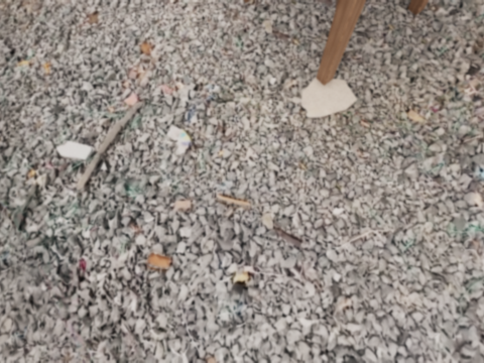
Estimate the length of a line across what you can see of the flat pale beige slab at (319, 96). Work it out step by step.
Real span ≈ 14.4 cm
Endpoints: (301, 102), (348, 87)
Span in pixels = √((348 − 301)² + (102 − 87)²) = 49 px
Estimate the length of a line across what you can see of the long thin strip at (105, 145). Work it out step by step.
Real span ≈ 28.7 cm
Endpoints: (76, 187), (137, 102)
Span in pixels = √((137 − 76)² + (187 − 102)²) = 105 px
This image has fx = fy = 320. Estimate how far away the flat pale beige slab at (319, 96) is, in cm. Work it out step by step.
Depth = focal length × real span / span in pixels = 320 × 14.4 / 49 = 94.0 cm
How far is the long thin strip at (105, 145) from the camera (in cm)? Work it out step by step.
Depth = focal length × real span / span in pixels = 320 × 28.7 / 105 = 87.5 cm
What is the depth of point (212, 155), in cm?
88.2
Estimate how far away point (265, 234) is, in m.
0.816
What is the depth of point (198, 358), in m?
0.777
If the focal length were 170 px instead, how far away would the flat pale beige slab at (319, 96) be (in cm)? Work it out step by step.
Depth = focal length × real span / span in pixels = 170 × 14.4 / 49 = 50.0 cm
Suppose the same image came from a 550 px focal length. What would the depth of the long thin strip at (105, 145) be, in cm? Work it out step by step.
Depth = focal length × real span / span in pixels = 550 × 28.7 / 105 = 150.3 cm
